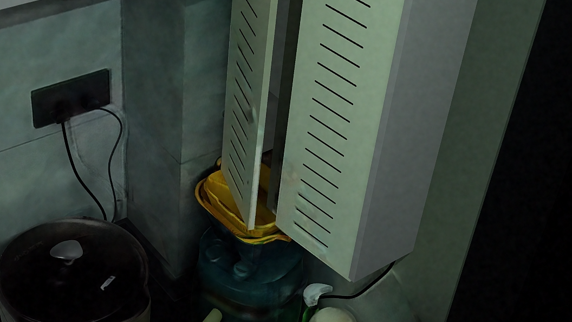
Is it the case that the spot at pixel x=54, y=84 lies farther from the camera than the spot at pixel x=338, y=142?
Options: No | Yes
Yes
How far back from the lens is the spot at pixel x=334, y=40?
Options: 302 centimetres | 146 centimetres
146 centimetres
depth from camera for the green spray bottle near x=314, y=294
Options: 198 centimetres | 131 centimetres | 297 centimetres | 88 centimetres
198 centimetres
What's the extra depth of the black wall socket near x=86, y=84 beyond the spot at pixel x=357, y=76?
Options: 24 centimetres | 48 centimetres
48 centimetres
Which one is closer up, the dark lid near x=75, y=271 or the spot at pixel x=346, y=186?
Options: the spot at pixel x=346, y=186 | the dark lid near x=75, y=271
the spot at pixel x=346, y=186
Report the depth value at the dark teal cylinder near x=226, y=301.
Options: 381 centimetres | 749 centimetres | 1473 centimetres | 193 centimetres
193 centimetres
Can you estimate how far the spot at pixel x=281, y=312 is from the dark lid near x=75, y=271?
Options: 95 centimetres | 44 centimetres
44 centimetres
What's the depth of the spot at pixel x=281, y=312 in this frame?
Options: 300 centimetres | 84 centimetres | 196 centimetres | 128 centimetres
196 centimetres
